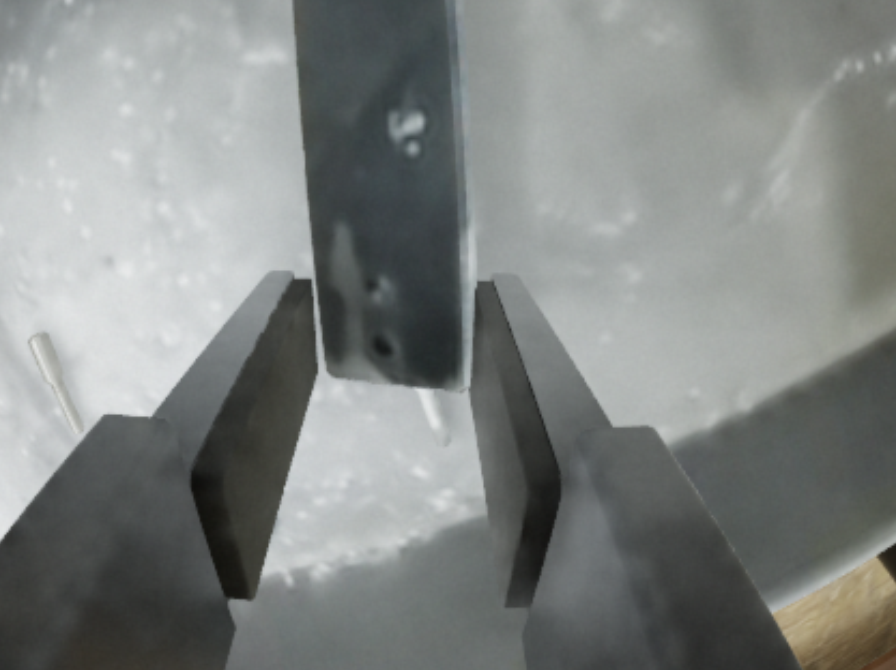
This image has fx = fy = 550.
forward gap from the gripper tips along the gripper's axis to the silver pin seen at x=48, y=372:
0.8 inches
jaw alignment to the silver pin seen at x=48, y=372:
3.5 inches to the left, then 1.0 inches down
